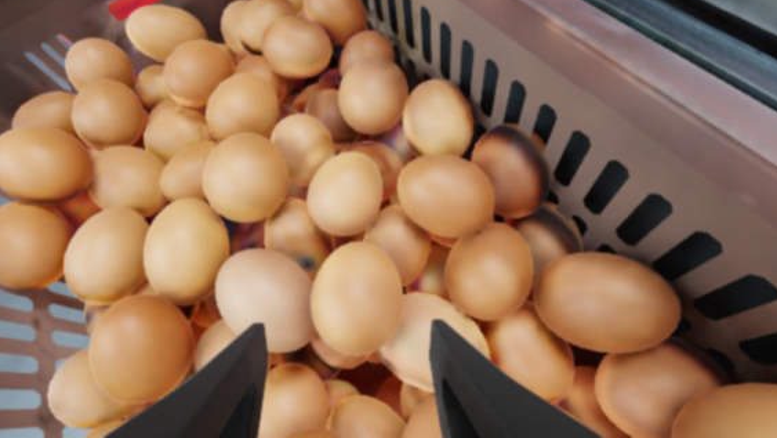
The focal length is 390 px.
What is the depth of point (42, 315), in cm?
22.8
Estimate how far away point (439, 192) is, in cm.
16.7
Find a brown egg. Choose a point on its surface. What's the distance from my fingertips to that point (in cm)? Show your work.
Where the fingertips would meet: pixel (348, 338), depth ≈ 11.0 cm
Brown egg: pixel (366, 293), depth ≈ 15.4 cm
Ahead = object depth - fingertip depth = 15.4 - 11.0 = 4.4 cm
Right of the fingertips ≈ 0.7 cm
Down from the fingertips ≈ -0.1 cm
Distance = √(ahead² + right² + down²) = √(4.4² + 0.7² + (-0.1)²) = 4.5 cm
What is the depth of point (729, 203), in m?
0.119
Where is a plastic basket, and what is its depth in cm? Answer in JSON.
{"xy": [674, 108], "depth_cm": 11.8}
